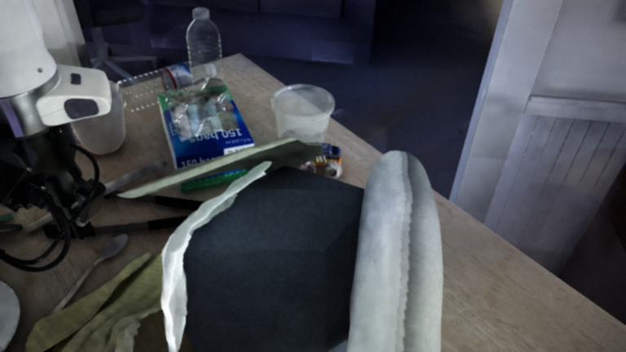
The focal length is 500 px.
Measured from the camera, the spoon at pixel (113,245) is 28 inches away.
The distance from the camera to pixel (475,148) exceeds that to the clear plastic container at pixel (293,109) by 14 inches.
Measured in 3D, the distance from the spoon at pixel (113,245) to pixel (375,143) is 75 inches.
When pixel (528,105) and pixel (375,143) are compared by distance to the camera, the closer is pixel (528,105).
